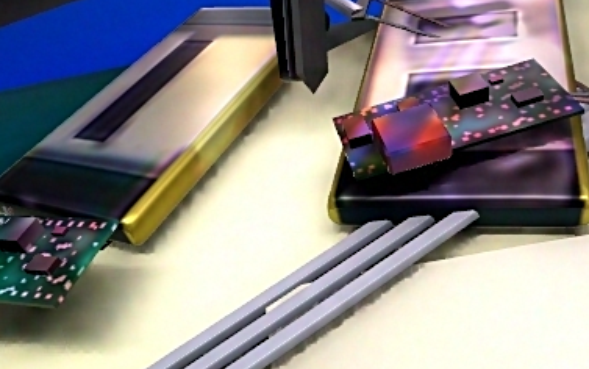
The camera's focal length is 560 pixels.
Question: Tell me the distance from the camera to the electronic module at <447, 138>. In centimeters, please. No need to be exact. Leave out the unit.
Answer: 11

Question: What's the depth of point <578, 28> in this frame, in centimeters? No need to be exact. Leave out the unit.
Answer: 17

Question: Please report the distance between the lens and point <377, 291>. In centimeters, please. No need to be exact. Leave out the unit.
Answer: 11

